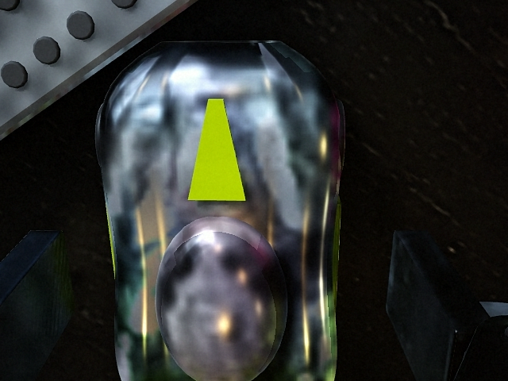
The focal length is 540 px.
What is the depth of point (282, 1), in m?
0.119
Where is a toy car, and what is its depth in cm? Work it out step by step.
Pixel: (263, 136)
Opposite edges: (106, 210), (341, 210)
Size in pixels = 341 - 106 = 235 px
Actual size ≈ 5.0 cm
Distance = focal length × actual size / size in pixels = 540 × 5.0 / 235 = 11.5 cm
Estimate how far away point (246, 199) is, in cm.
11.5
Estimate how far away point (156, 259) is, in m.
0.121
